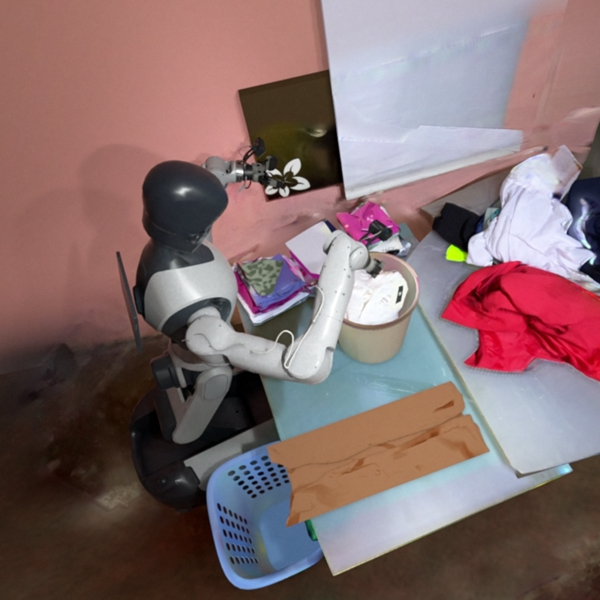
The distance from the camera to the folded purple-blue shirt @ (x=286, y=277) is 1.7 metres.
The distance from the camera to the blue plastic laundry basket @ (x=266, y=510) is 2.1 metres.
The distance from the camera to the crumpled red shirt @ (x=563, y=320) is 1.3 metres.
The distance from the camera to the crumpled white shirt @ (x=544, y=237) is 1.4 metres.
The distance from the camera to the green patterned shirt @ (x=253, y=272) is 1.7 metres.
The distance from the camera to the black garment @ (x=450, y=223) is 1.8 metres.
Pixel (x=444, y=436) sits 1.4 metres from the camera.
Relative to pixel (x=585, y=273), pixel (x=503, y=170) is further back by 0.5 metres.
